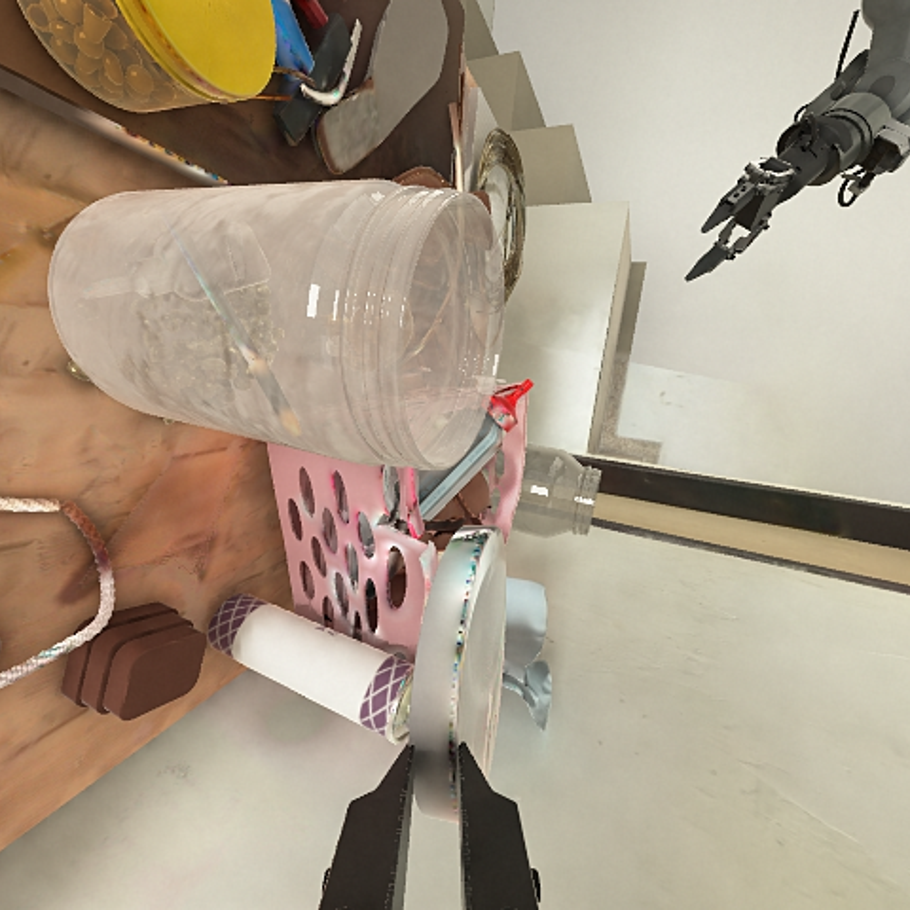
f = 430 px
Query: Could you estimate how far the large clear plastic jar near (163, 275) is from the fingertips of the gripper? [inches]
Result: 7.9
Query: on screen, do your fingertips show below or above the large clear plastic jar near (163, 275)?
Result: below
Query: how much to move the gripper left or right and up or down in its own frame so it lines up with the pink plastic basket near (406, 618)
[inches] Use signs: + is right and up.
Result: [-1.1, -1.0]
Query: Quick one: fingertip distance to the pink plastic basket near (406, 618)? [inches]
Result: 7.3
